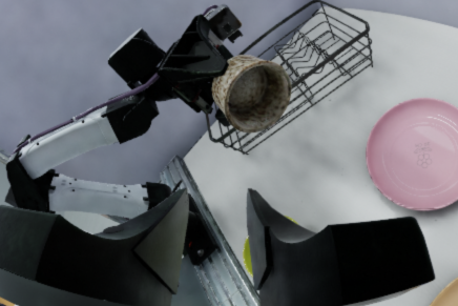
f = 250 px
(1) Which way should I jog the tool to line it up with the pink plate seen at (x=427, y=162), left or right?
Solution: Right.
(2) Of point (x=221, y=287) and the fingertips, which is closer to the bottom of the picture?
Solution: Point (x=221, y=287).
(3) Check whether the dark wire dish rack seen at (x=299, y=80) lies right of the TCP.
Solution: Yes.
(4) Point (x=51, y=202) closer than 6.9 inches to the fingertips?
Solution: No.
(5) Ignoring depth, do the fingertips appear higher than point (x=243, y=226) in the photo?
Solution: Yes.
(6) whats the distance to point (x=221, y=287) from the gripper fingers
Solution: 15.5 inches.
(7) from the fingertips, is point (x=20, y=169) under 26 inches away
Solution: Yes.
